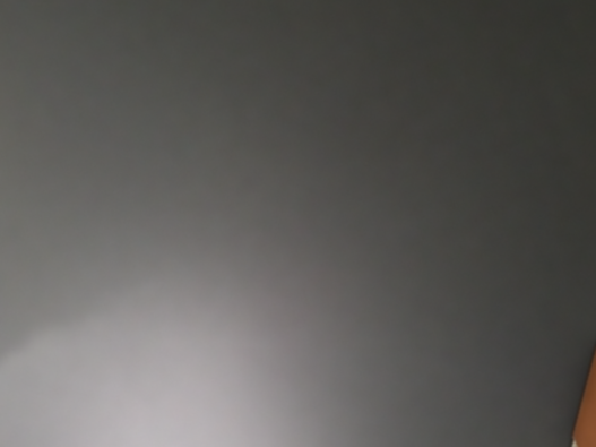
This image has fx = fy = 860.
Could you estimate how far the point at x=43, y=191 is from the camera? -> 71 mm
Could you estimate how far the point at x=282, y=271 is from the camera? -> 76 mm
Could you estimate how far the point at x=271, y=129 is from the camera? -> 69 mm
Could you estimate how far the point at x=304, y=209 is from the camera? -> 73 mm
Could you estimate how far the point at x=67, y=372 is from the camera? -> 81 mm
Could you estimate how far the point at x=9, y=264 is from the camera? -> 75 mm
